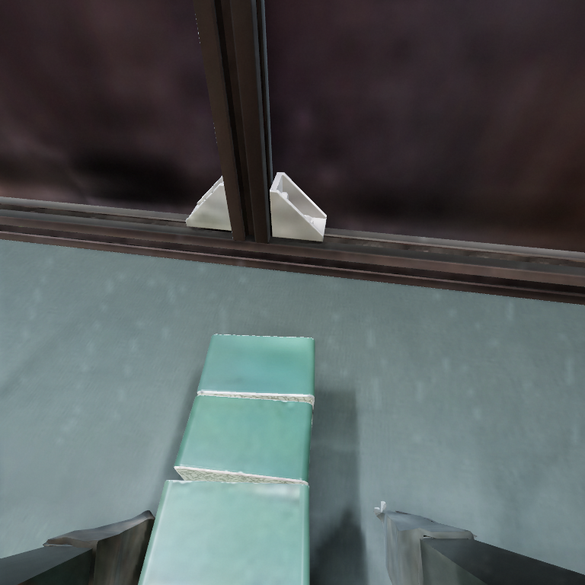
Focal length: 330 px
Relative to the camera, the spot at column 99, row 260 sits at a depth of 197 millimetres.
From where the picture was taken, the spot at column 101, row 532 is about 76 millimetres away.
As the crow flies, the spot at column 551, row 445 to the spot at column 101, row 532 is 150 millimetres.
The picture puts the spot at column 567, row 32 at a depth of 116 millimetres.
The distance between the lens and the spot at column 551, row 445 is 125 millimetres.
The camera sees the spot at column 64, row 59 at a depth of 150 millimetres.
